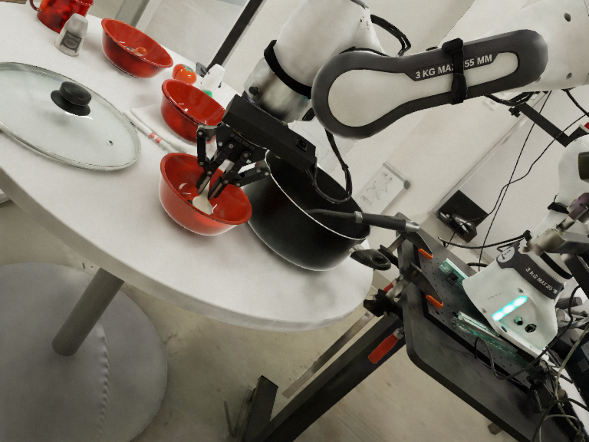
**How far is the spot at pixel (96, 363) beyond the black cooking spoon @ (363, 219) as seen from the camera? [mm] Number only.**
389

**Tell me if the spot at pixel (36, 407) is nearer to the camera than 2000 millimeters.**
Yes

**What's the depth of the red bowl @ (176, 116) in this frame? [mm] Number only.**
917

